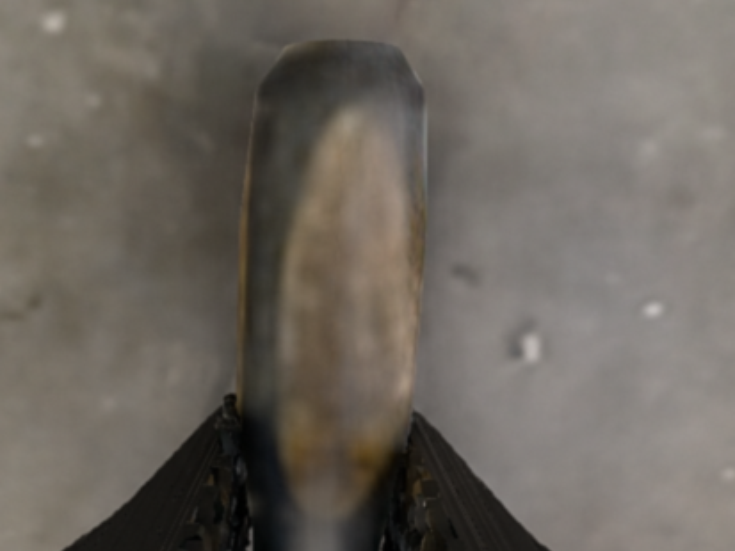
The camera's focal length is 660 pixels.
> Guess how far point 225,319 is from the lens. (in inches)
Somewhere near 4.6 in.
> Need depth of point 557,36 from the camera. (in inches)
4.4 in or so.
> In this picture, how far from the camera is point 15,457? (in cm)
Roughly 12.0 cm.
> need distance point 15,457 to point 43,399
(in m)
Roughly 0.014 m.
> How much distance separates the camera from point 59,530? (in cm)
12.4 cm, roughly.
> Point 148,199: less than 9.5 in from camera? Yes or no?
Yes
